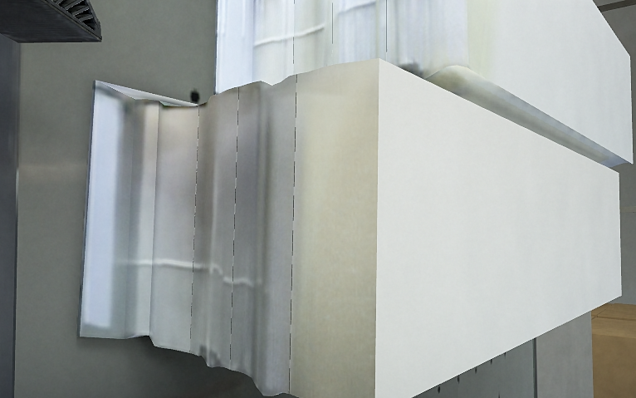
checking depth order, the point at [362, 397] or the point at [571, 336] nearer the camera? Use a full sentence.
Looking at the point at [362, 397] and the point at [571, 336], the camera sits closer to the point at [362, 397].

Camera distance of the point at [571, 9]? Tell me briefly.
The depth of the point at [571, 9] is 0.341 m.

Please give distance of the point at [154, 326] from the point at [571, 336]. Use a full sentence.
The direct distance between the point at [154, 326] and the point at [571, 336] works out to 0.753 m.

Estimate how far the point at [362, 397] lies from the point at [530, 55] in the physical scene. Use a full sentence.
In the real scene, the point at [530, 55] and the point at [362, 397] are separated by 0.194 m, point to point.

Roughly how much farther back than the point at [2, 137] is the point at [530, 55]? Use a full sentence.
The offset in depth of the point at [530, 55] relative to the point at [2, 137] is 0.073 m.

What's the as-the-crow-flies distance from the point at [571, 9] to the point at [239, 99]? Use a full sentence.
From the point at [571, 9] to the point at [239, 99] it is 0.246 m.

